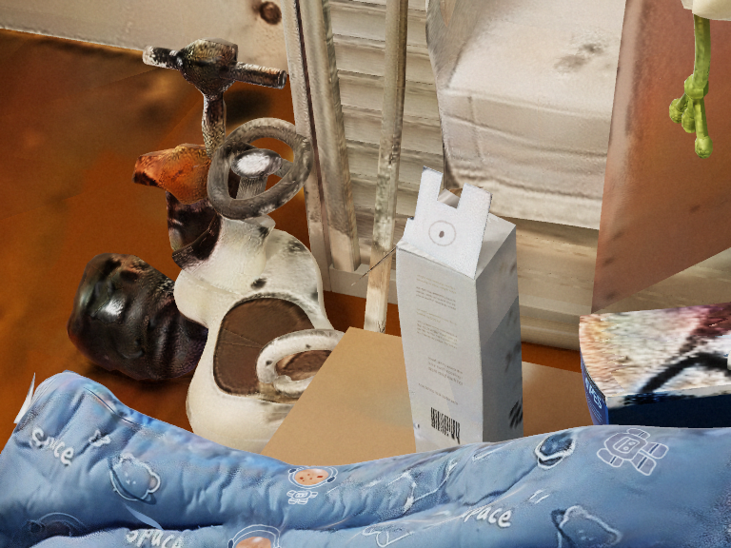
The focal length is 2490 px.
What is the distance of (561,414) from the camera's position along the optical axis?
2.96 metres

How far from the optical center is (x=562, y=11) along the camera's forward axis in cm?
337.8

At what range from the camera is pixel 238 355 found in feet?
11.84

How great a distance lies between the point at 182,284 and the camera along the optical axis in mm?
3775

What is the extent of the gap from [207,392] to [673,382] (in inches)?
46.58

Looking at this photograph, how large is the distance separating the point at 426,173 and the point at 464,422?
0.29m

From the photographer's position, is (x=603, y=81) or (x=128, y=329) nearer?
(x=603, y=81)

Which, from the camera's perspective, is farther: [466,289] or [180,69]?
[180,69]

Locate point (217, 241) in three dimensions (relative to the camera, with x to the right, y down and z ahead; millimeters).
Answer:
(-223, -50, 3753)

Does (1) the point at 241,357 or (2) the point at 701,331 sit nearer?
(2) the point at 701,331

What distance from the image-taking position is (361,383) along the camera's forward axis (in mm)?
3042

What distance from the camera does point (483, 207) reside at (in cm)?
257.5

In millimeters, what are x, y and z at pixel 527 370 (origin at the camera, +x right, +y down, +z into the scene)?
(198, 118, 3035)

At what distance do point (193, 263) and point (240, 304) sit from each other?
105 millimetres

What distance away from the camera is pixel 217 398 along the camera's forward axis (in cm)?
354.6

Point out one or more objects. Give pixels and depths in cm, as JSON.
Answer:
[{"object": "tall white carton", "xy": [454, 279], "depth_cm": 260.9}, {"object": "white ride-on toy", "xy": [253, 283], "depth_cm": 375.5}]

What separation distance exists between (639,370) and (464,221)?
0.24 m

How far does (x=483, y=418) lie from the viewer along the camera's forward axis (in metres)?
2.69
